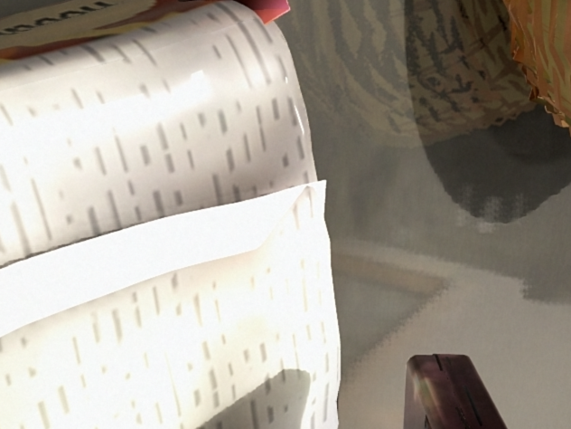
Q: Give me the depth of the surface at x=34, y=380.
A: 0.141 metres
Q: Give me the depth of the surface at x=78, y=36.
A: 0.147 metres
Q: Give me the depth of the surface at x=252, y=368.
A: 0.171 metres
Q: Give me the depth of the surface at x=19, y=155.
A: 0.131 metres
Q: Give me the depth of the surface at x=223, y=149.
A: 0.154 metres
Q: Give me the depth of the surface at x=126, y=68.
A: 0.143 metres
